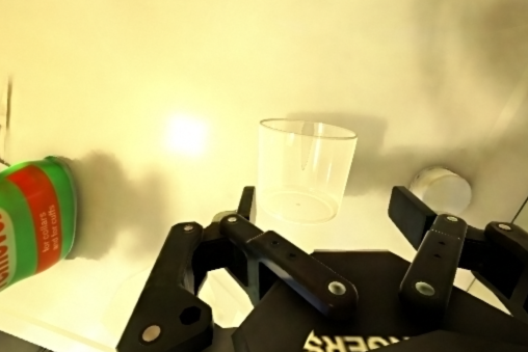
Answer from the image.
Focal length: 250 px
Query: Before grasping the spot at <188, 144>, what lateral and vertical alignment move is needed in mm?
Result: Left: 107 millimeters, up: 15 millimeters
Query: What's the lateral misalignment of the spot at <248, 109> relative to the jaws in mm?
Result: Left: 52 millimeters
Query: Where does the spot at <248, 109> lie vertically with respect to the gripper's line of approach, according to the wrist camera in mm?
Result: Up: 46 millimeters
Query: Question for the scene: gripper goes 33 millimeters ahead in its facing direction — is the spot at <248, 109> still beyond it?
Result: Yep
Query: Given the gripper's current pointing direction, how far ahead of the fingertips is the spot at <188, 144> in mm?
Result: 62 millimeters
